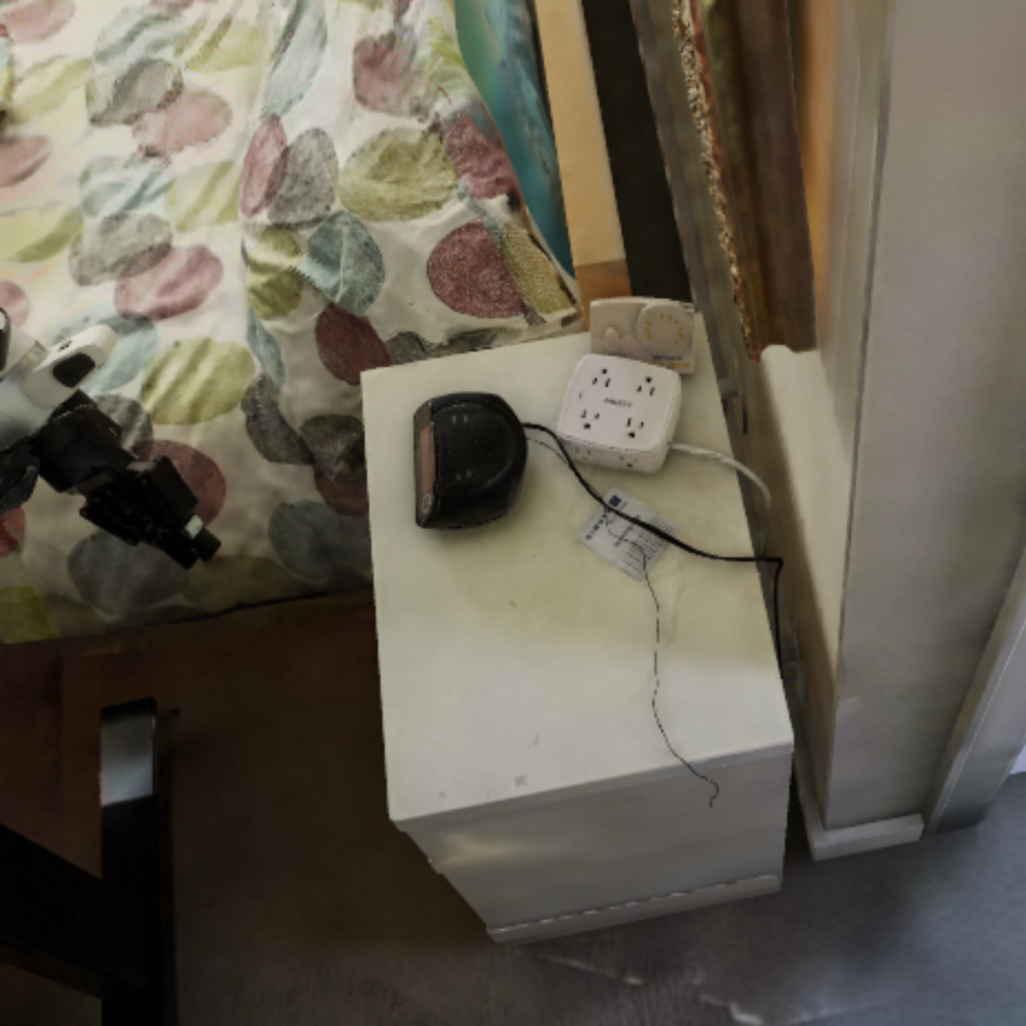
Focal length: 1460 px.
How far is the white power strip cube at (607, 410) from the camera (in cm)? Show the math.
Actual size ≈ 11.1 cm
Endpoints: (564, 400), (674, 427)
Size in the image = √((674 - 564)² + (427 - 400)²) = 113 px
Distance = focal length · actual size / size in the image = 1460 · 11.1 / 113 = 143.4 cm
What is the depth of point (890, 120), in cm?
66.1
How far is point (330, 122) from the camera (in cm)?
168.9
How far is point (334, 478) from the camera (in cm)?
175.9
